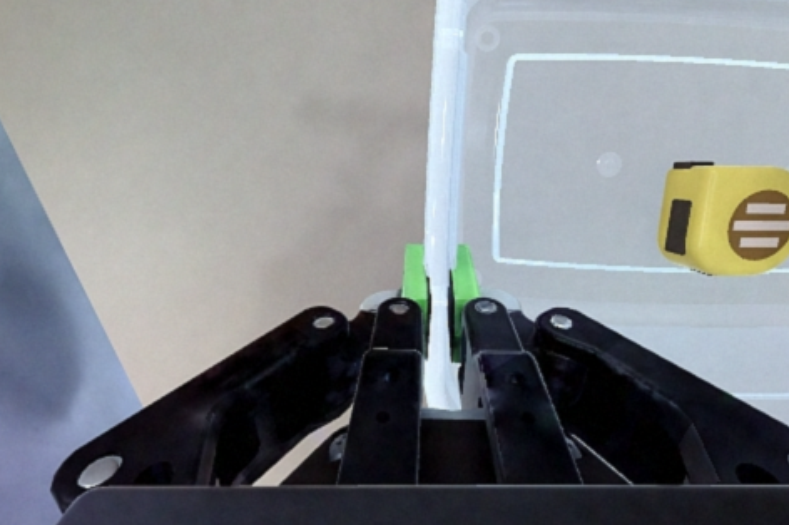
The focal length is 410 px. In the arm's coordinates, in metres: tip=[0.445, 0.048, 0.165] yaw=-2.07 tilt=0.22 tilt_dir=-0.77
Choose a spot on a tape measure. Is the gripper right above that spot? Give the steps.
Tape measure: at (754, 218)
Spot straight below the gripper: (421, 226)
Error right in the picture: about 0.163 m
Error up in the picture: about 0.010 m
Picture right, in the arm's axes = (cos(yaw), sin(yaw)) = (cos(-2.07), sin(-2.07)) = (-0.479, -0.878)
Picture up, in the arm's axes = (-sin(yaw), cos(yaw)) = (0.878, -0.479)
Move = error right * picture right + error up * picture up = 0.163 * (-0.479, -0.878) + 0.010 * (0.878, -0.479) = (-0.069, -0.148) m
New position = tip + move = (0.445, 0.048) + (-0.069, -0.148) = (0.376, -0.100) m
Length of the move = sqrt((-0.069)^2 + (-0.148)^2) = 0.163 m
Lined up (within 0.02 m)? 0.163 >= 0.02, so no
